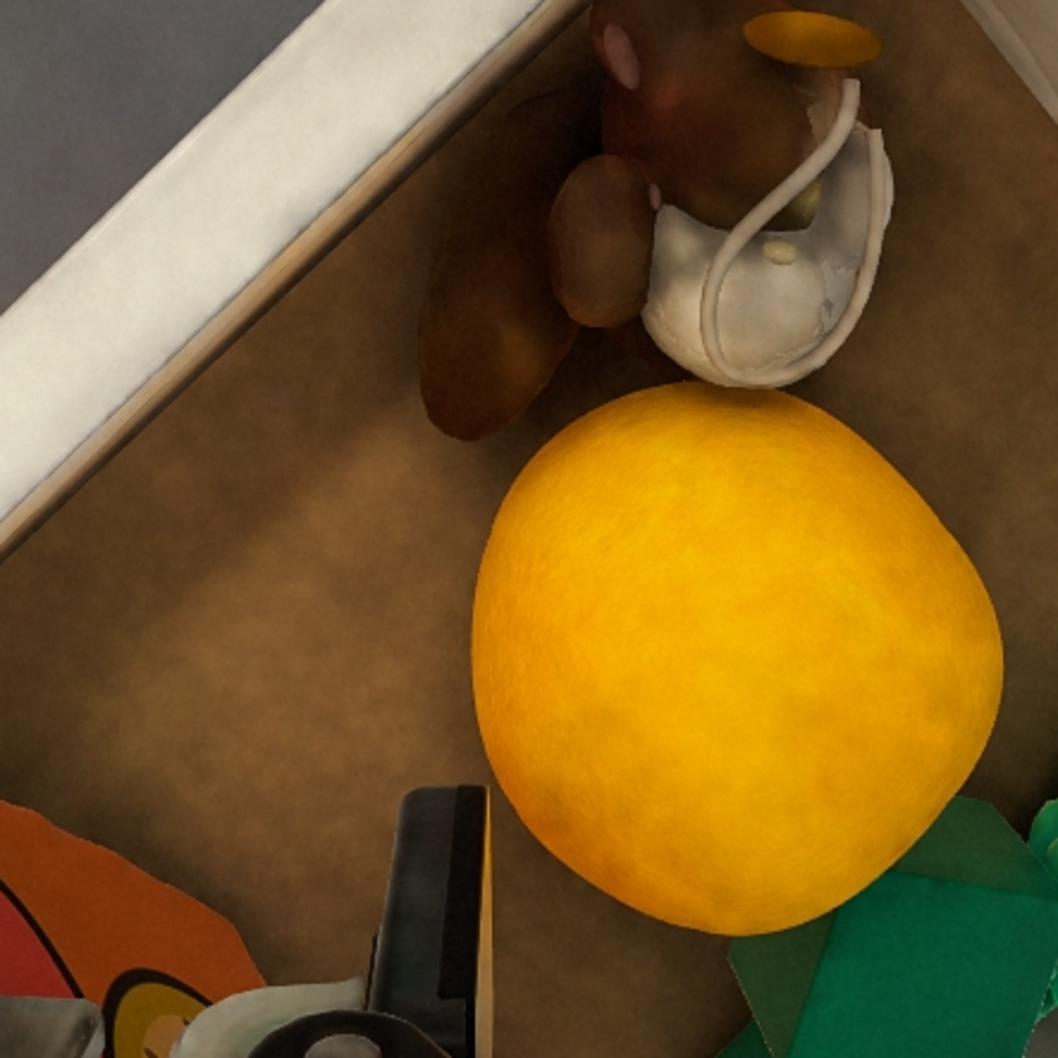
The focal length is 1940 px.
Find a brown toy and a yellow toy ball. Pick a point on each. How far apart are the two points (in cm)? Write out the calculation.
Brown toy: pixel (763, 94), depth ~ 19.8 cm
Yellow toy ball: pixel (753, 545), depth ~ 19.8 cm
Difference in the image plane ~ 4.6 cm
Depth difference = 19.8 - 19.8 = 0.0 cm
Total distance = sqrt(difference in the image plane**2 + depth difference**2) = sqrt(4.6**2 + 0.0**2) = 4.6 cm
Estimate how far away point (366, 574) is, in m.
0.248
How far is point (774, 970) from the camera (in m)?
0.252
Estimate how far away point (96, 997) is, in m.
0.202
